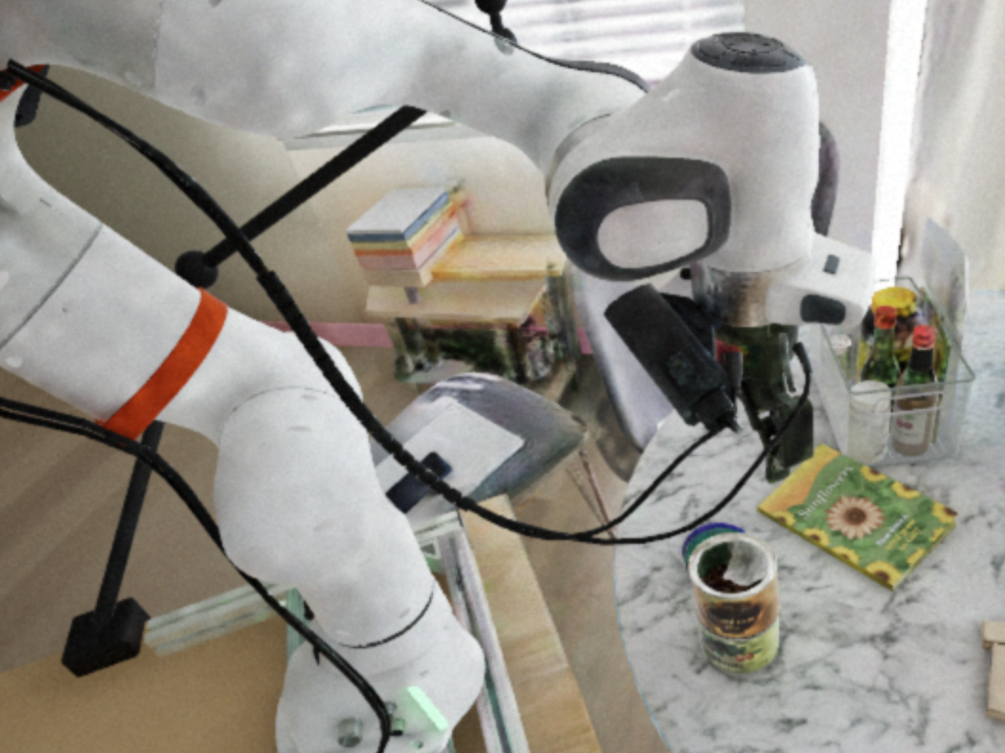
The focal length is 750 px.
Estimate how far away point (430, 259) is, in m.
2.288
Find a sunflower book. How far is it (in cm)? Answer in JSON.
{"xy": [884, 518], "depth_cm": 88.2}
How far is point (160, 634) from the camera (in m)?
0.942
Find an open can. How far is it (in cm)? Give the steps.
Location: (741, 588)
Opposite edges: (730, 532), (736, 636)
Span in the image = √((736 - 730)² + (636 - 532)²) = 104 px
Physical span ≈ 10.3 cm
Depth = focal length · physical span / span in the image = 750 · 10.3 / 104 = 74.3 cm
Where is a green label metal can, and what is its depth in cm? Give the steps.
Location: (715, 651)
Opposite edges: (699, 638), (778, 644)
Span in the image = √((778 - 699)² + (644 - 638)²) = 79 px
Physical span ≈ 8.1 cm
Depth = focal length · physical span / span in the image = 750 · 8.1 / 79 = 76.9 cm
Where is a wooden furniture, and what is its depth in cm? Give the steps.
Location: (508, 269)
Opposite edges: (379, 315), (573, 315)
Span in the image = 573 - 379 = 194 px
Physical span ≈ 62.8 cm
Depth = focal length · physical span / span in the image = 750 · 62.8 / 194 = 242.8 cm
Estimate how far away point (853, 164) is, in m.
1.969
